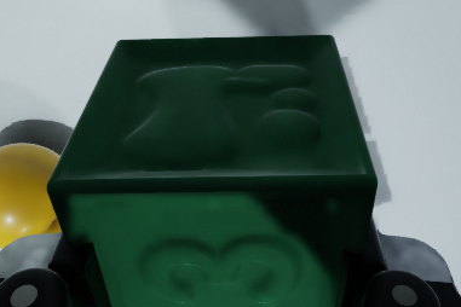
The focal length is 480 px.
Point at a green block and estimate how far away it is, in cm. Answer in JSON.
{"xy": [265, 127], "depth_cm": 9.3}
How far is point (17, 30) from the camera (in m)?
0.245
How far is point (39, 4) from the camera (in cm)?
23.7
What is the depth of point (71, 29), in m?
0.245
